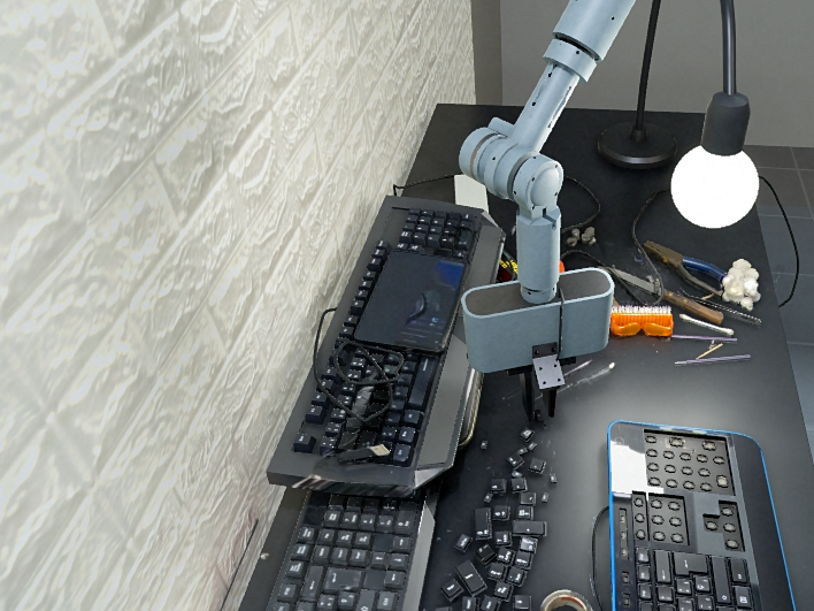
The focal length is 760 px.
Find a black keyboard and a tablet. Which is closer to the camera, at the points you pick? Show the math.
Black keyboard: pixel (729, 563), depth ≈ 75.4 cm
Tablet: pixel (411, 289), depth ≈ 94.6 cm
Depths: 75.4 < 94.6
Closer to the camera: black keyboard
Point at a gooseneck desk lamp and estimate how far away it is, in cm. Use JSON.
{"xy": [719, 175], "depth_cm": 76.2}
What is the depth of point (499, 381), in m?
0.966
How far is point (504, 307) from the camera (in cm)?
77.3
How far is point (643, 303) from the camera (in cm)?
105.1
